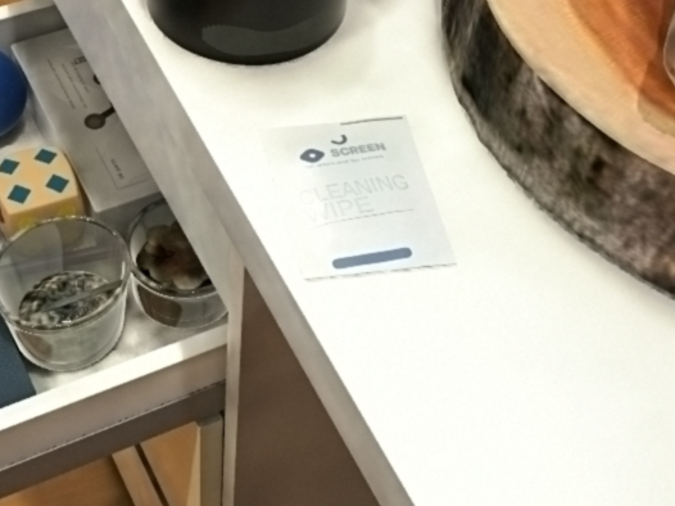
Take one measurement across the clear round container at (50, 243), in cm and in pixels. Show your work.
True span ≈ 9.4 cm
Endpoints: (60, 215), (60, 371)
Apparent span = 371 − 215 = 156 px
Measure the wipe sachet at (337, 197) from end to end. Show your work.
True span ≈ 6.6 cm
Endpoints: (279, 204), (430, 188)
Apparent span = √((430 − 279)² + (204 − 188)²) = 152 px
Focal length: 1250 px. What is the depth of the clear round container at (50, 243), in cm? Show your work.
Depth = focal length × true span ÷ apparent span = 1250 × 9.4 ÷ 156 = 75.3 cm
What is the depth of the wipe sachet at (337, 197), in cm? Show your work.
Depth = focal length × true span ÷ apparent span = 1250 × 6.6 ÷ 152 = 54.3 cm
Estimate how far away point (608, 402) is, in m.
0.48
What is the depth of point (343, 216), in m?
0.52
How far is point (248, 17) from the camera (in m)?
0.55
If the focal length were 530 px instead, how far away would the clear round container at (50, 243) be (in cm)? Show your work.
Depth = focal length × true span ÷ apparent span = 530 × 9.4 ÷ 156 = 31.9 cm
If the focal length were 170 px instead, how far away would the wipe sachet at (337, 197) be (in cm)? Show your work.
Depth = focal length × true span ÷ apparent span = 170 × 6.6 ÷ 152 = 7.4 cm
